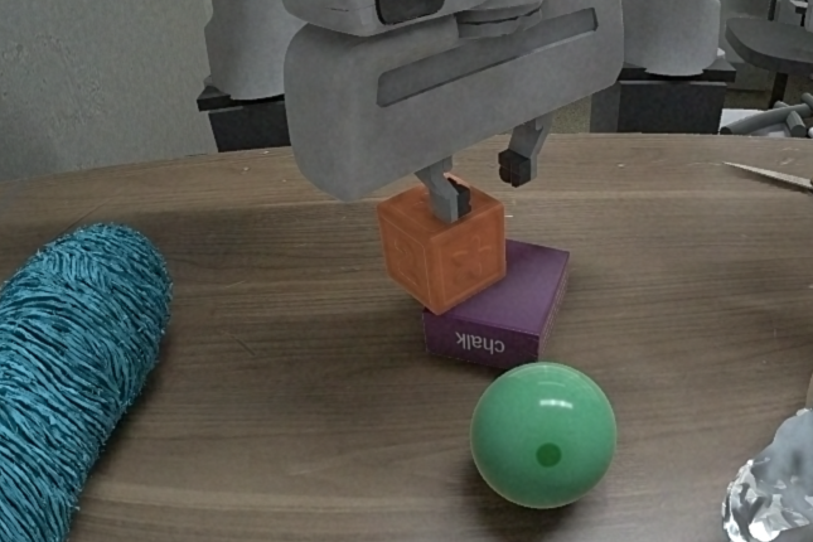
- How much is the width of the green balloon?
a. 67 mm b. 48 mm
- a
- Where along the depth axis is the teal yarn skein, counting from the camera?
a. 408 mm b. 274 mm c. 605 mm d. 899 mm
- b
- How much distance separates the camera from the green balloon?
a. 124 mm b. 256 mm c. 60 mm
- b
